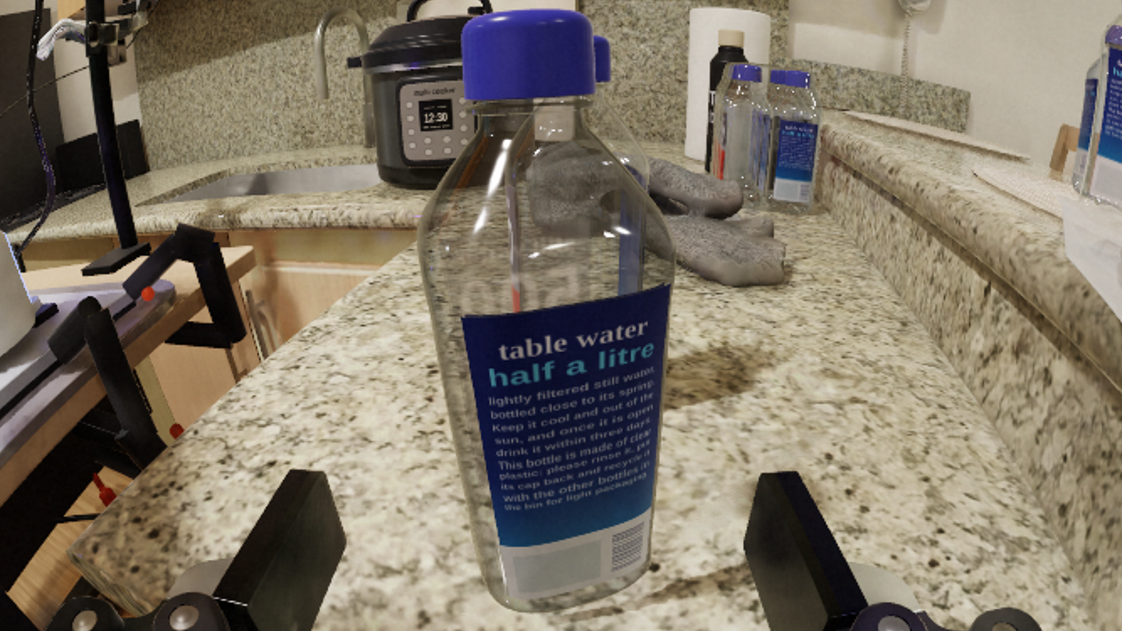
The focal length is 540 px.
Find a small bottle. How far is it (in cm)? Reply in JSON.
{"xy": [586, 397], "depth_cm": 12.6}
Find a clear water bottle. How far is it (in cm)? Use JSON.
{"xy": [1114, 155], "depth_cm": 19.8}
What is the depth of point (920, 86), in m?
0.928
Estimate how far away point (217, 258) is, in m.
0.431
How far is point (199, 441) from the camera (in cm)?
24.7
